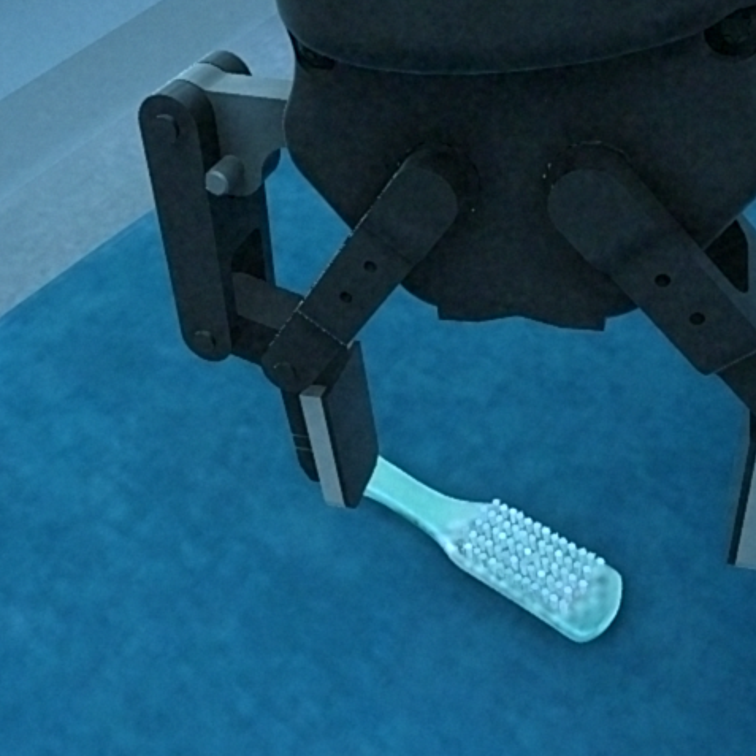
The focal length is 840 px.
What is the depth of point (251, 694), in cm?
32.7
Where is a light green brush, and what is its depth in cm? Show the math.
Position in the image: (533, 555)
Endpoints: (471, 575), (514, 508)
Size in the image = sqrt((514 - 471)^2 + (575 - 508)^2) = 80 px
True size ≈ 3.2 cm
Distance from the camera = focal length * true size / size in the image = 840 * 3.2 / 80 = 33.6 cm
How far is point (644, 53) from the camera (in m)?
0.12
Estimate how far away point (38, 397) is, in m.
0.47
